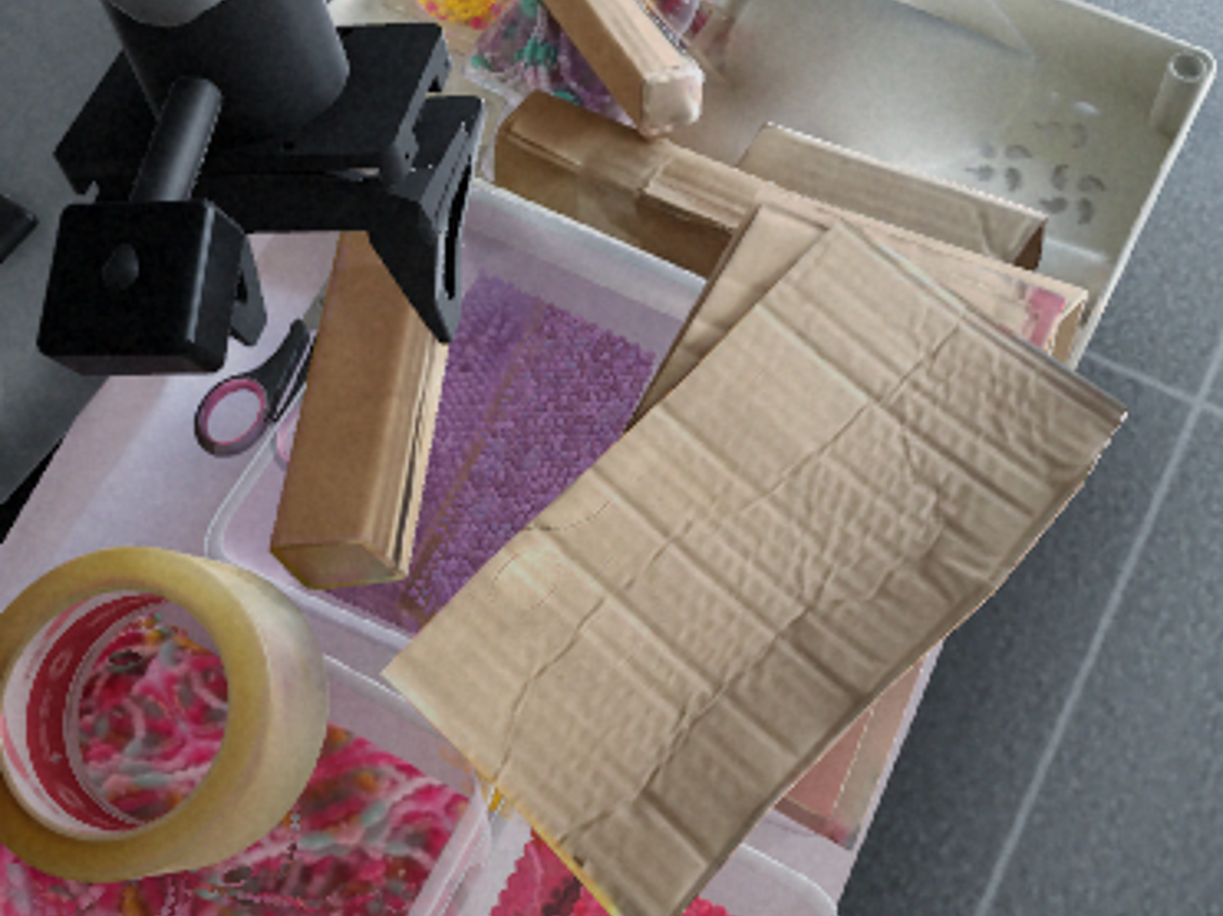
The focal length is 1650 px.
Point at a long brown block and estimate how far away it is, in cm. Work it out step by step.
Position in the image: (360, 528)
Endpoints: (300, 403), (431, 429)
Span in the image = sqrt((431 - 300)**2 + (429 - 403)**2) = 134 px
Real span ~ 4.6 cm
Distance = focal length * real span / span in the image = 1650 * 4.6 / 134 = 56.6 cm
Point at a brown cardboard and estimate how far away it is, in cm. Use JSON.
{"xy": [1036, 331], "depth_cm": 56.5}
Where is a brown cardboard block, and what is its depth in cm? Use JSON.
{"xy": [647, 51], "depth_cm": 64.6}
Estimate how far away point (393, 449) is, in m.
0.568
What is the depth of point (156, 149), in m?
0.436
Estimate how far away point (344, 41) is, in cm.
50.4
